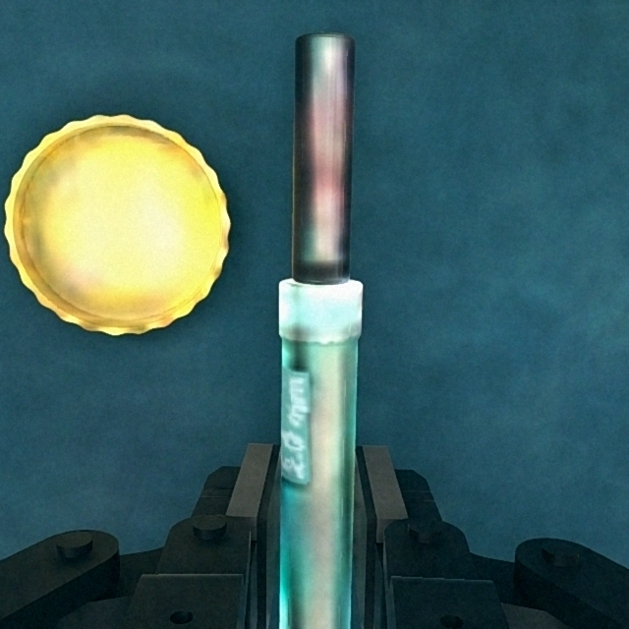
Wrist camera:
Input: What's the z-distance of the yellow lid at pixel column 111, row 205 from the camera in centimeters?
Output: 17.0cm
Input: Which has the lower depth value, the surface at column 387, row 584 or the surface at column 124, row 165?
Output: The surface at column 387, row 584
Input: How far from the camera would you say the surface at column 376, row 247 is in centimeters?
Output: 18.4cm
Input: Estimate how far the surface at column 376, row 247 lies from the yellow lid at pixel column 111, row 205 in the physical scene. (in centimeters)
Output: 6.4cm
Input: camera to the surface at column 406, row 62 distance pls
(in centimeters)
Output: 17.7cm
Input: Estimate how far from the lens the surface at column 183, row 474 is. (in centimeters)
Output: 18.8cm
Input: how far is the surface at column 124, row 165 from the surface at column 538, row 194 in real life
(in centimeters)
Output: 10.2cm
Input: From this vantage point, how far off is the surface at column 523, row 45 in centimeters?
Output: 18.0cm
